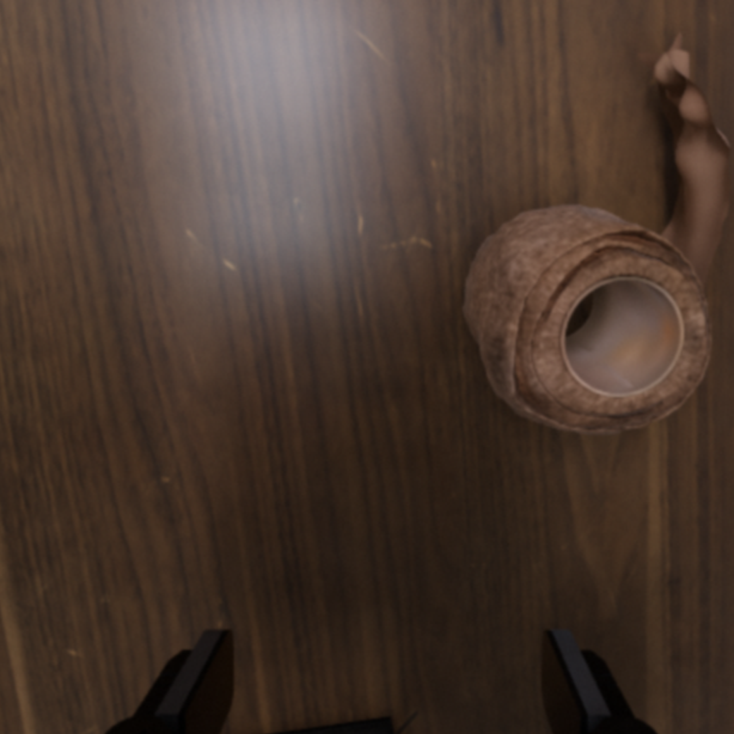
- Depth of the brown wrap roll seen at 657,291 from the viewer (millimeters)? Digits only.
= 164
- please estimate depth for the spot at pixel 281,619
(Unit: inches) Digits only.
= 11.1
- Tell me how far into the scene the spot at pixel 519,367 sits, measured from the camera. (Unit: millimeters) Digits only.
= 177
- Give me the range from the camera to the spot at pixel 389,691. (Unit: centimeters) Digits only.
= 28.8
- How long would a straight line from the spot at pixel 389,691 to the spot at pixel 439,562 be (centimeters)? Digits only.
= 6.7
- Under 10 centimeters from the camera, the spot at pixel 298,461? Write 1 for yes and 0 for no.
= 0
